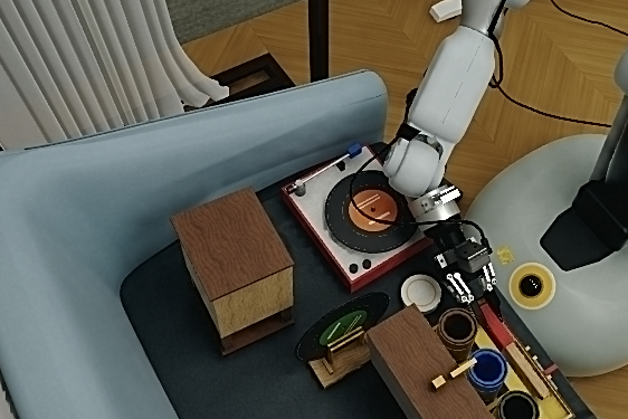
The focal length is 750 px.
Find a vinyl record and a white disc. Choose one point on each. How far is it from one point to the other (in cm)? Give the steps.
Vinyl record: pixel (325, 331), depth ≈ 116.1 cm
White disc: pixel (419, 285), depth ≈ 133.8 cm
Difference in the image plane ≈ 15.5 cm
Depth difference = 133.8 − 116.1 = 17.7 cm
Distance = √(difference in the image plane² + depth difference²) = √(15.5² + 17.7²) = 23.5 cm
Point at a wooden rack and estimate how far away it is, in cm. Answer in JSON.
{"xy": [324, 365], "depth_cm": 124.9}
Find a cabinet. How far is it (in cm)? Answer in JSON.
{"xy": [229, 289], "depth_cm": 107.0}
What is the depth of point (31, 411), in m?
0.880
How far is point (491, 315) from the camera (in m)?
1.268
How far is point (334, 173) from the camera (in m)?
1.411
